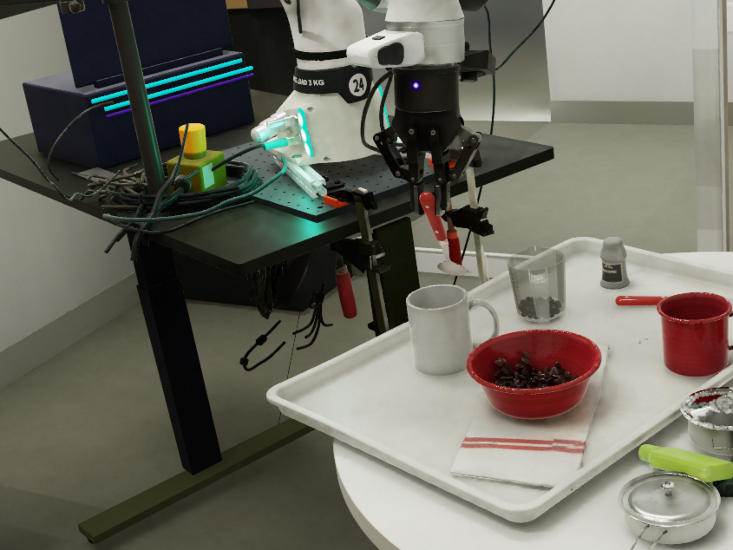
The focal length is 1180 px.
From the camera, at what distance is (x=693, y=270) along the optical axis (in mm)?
1720

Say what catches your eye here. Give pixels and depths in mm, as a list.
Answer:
- red handled spoon (460, 270): 1477 mm
- white mug (435, 342): 1525 mm
- red mug (690, 355): 1437 mm
- transparent container (539, 283): 1598 mm

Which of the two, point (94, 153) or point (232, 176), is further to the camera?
point (94, 153)

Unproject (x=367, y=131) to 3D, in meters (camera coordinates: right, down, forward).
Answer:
(0.001, -0.218, 1.791)

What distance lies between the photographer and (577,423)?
1.38 meters

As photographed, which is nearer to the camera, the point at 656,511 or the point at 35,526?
the point at 656,511

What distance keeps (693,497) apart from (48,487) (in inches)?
80.63

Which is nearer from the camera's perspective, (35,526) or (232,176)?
(232,176)

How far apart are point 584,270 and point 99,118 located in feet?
2.86

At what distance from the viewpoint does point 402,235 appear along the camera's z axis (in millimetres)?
1800

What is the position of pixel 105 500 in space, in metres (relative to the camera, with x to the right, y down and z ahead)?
(-0.613, 0.529, 2.780)

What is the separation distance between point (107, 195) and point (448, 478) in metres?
0.84

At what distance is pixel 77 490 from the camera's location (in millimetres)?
2837

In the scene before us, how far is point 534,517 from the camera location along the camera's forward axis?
3.998ft

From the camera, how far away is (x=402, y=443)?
4.580 feet

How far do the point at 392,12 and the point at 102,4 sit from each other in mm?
890

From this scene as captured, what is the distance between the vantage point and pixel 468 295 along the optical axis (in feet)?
5.67

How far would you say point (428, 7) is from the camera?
4.223 feet
